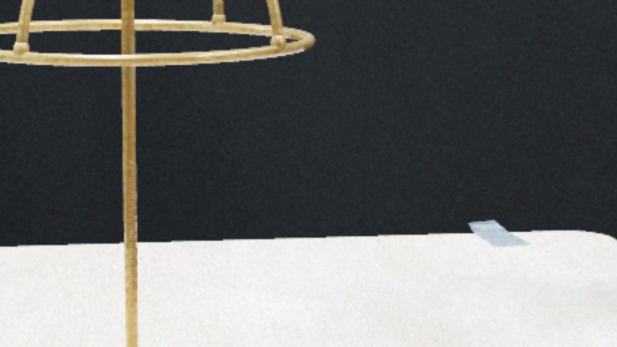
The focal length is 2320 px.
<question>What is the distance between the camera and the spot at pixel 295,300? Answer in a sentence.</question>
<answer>The z-distance from the camera to the spot at pixel 295,300 is 127 cm.</answer>
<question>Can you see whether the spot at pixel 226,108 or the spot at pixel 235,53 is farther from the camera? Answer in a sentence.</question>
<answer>Between the spot at pixel 235,53 and the spot at pixel 226,108, the one that lies farther from the camera is the spot at pixel 226,108.</answer>
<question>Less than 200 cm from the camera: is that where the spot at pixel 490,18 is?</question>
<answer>no</answer>
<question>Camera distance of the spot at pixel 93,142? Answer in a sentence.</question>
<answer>Relative to the camera, the spot at pixel 93,142 sits at a depth of 240 cm.</answer>
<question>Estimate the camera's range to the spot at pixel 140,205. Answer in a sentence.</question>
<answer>From the viewpoint of this photo, the spot at pixel 140,205 is 241 cm away.</answer>
